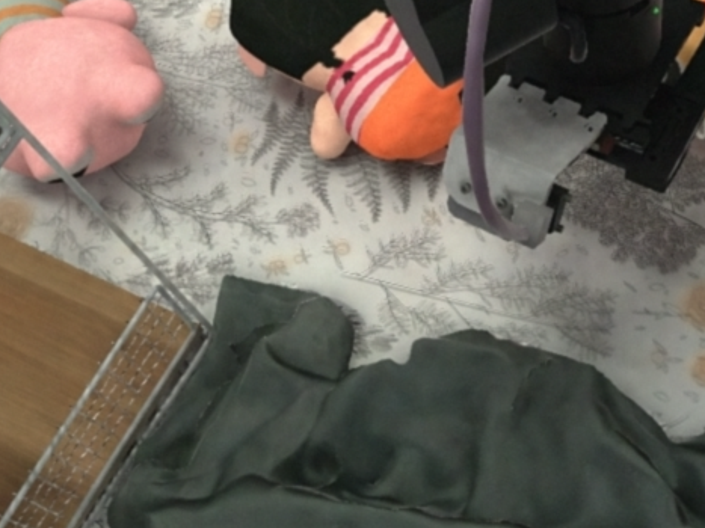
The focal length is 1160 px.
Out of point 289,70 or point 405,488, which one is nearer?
point 405,488

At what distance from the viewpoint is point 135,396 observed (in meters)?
0.681

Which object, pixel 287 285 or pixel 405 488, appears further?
pixel 287 285

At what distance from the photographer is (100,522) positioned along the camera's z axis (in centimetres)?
67.9

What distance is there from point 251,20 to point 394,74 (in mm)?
95

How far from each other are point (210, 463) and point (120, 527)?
0.207 feet

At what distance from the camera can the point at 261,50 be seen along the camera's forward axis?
73.1 centimetres

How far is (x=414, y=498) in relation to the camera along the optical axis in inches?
24.79

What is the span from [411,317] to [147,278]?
174 millimetres

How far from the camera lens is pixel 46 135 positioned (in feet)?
2.347

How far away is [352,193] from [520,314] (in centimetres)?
13.8

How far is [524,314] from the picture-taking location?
67.7cm

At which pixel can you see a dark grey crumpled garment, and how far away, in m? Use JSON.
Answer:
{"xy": [272, 494], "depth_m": 0.621}

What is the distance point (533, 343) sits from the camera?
667mm

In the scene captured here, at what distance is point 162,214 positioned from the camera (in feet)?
2.510

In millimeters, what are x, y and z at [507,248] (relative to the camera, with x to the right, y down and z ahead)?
(94, -10, 699)

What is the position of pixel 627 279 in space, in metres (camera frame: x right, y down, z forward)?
(0.161, 0.009, 0.672)
